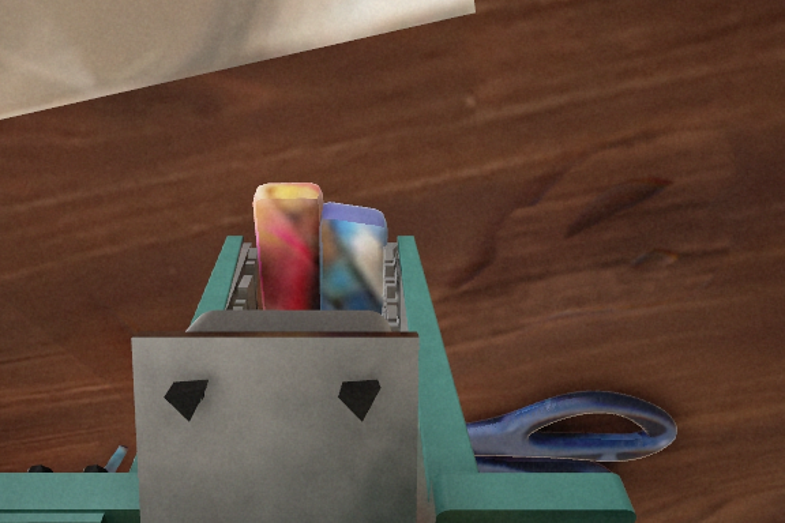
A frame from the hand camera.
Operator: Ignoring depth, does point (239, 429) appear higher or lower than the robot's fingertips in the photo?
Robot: lower
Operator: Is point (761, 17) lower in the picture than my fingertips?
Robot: no
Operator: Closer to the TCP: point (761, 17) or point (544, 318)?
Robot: point (544, 318)
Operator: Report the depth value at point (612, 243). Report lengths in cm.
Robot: 25.7 cm
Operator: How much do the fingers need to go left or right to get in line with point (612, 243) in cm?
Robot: 11.0 cm right
